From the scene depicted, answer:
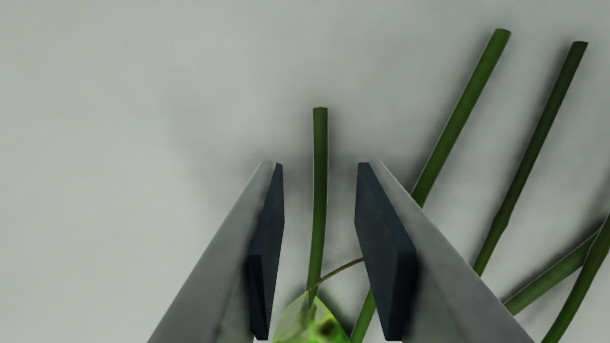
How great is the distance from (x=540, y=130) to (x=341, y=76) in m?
0.068

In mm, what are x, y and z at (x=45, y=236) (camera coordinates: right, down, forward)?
(-101, 26, 115)

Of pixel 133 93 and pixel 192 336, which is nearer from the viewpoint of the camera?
pixel 192 336

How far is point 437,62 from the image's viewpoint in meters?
0.093

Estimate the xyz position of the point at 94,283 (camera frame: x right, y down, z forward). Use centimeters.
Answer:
(-8.7, 4.6, 12.1)

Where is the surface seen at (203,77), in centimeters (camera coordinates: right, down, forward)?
(-3.3, -3.1, 9.6)

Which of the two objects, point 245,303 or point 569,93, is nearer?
point 245,303

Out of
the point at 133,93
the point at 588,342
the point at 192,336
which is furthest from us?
the point at 588,342

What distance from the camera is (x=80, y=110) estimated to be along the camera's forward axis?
0.328 feet

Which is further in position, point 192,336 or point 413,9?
point 413,9

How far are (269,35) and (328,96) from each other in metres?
0.026

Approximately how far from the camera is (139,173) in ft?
0.350

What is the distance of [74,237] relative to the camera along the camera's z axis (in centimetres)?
11.5

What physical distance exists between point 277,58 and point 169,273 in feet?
0.309

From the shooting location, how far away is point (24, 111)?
100 millimetres

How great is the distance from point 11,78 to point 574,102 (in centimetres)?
18.7

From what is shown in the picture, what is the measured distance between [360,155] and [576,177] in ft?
0.260

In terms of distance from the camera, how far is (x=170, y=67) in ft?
0.313

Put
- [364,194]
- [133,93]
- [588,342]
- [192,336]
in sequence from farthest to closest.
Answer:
[588,342], [133,93], [364,194], [192,336]

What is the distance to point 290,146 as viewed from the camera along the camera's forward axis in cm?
10.2

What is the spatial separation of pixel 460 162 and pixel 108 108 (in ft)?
0.406

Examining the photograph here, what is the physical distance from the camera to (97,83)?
9.7cm

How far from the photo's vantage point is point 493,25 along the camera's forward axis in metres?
0.090
